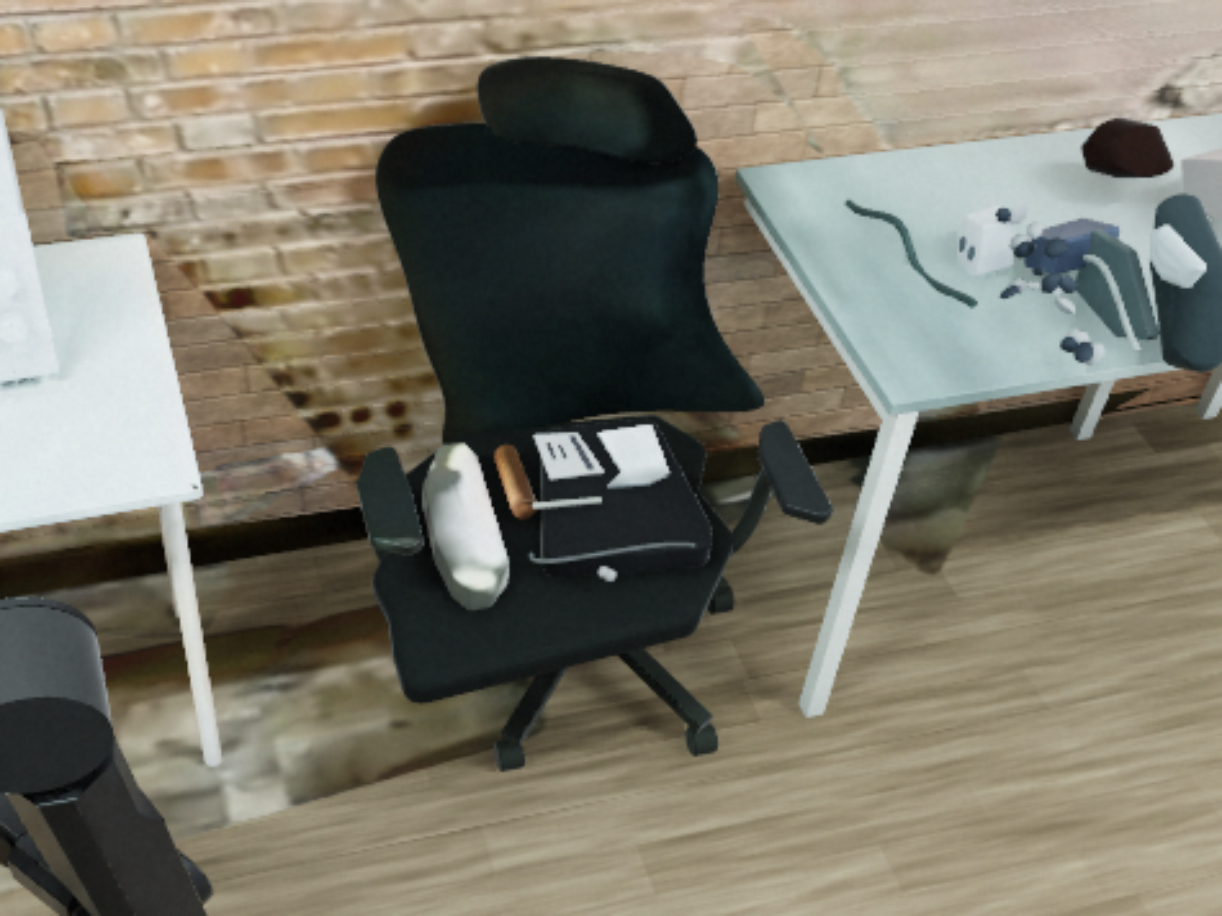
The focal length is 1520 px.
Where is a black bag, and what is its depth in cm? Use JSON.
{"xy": [603, 536], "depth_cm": 232.4}
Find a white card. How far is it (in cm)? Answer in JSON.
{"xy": [554, 448], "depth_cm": 244.9}
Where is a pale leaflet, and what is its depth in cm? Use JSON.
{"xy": [641, 469], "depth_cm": 242.1}
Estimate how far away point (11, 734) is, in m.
1.14
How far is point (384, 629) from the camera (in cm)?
285.0
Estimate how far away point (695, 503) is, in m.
2.38
